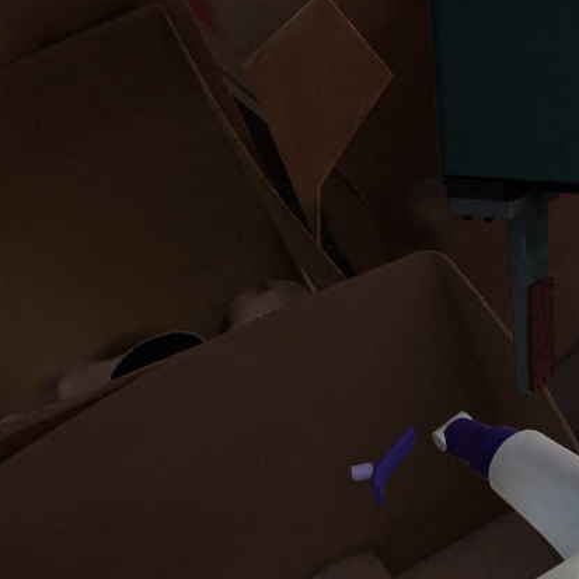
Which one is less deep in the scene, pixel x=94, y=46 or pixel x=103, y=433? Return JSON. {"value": "pixel x=103, y=433"}
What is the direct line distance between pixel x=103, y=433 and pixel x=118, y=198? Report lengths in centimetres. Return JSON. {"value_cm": 59}
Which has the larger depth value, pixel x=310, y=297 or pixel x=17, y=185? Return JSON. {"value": "pixel x=17, y=185"}
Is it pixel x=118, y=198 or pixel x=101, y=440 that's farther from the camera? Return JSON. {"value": "pixel x=118, y=198"}
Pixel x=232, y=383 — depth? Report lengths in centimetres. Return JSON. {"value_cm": 145}
